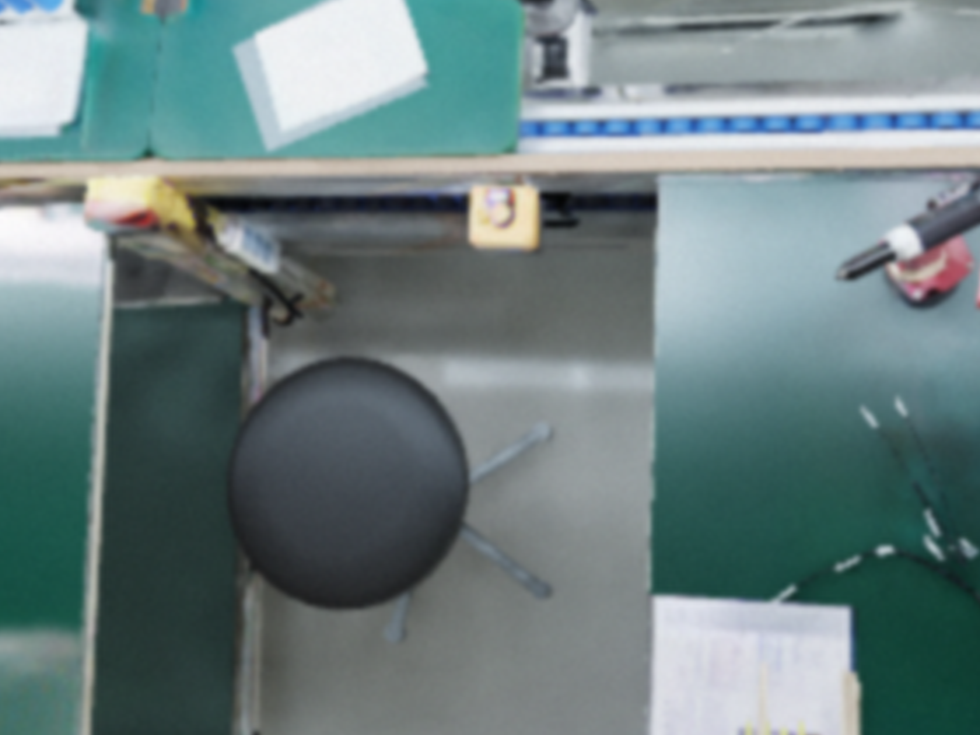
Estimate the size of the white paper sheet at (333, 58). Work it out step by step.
Actual span ≈ 23.2 cm
Edge pixels: (249, 93), (412, 26)
Apparent span = √((412 - 249)² + (93 - 26)²) = 176 px
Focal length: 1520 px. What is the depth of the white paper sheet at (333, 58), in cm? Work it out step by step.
Distance = focal length × actual span / apparent span = 1520 × 23.2 / 176 = 200.4 cm
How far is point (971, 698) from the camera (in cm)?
159.8
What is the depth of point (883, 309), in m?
1.725
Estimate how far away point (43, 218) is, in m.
2.083
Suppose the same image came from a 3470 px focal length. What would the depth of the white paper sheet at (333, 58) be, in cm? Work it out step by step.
Distance = focal length × actual span / apparent span = 3470 × 23.2 / 176 = 457.4 cm
